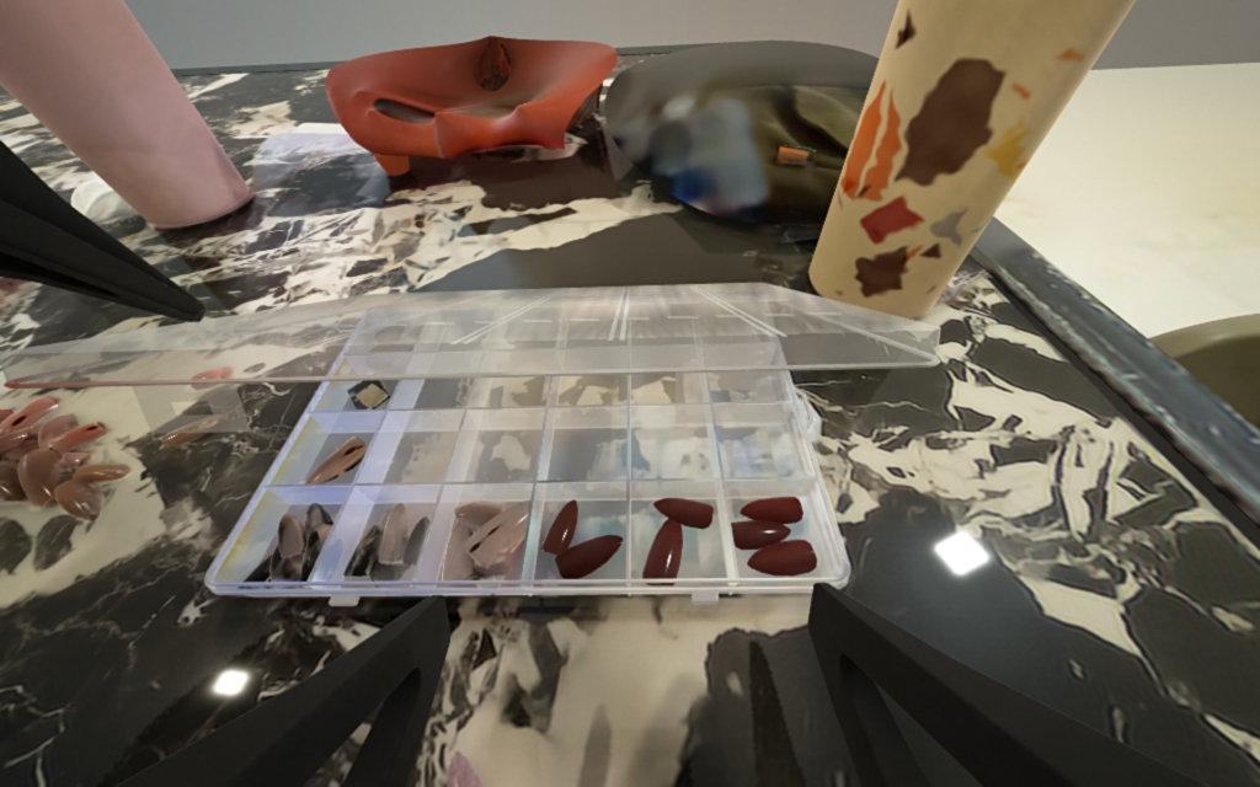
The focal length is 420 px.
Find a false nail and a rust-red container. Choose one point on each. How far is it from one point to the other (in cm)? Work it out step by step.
False nail: at (369, 557), depth ~ 14.4 cm
Rust-red container: at (439, 87), depth ~ 37.6 cm
Offset across the image ~ 34.0 cm
Depth offset = 37.6 - 14.4 = 23.2 cm
Distance = sqrt(offset across the image**2 + depth offset**2) = sqrt(34.0**2 + 23.2**2) = 41.2 cm
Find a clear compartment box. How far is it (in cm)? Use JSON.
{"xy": [622, 416], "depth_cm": 17.3}
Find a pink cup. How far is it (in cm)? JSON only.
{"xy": [154, 124], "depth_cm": 26.5}
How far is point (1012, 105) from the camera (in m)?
0.138
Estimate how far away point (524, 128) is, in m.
0.307
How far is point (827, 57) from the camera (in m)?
0.331
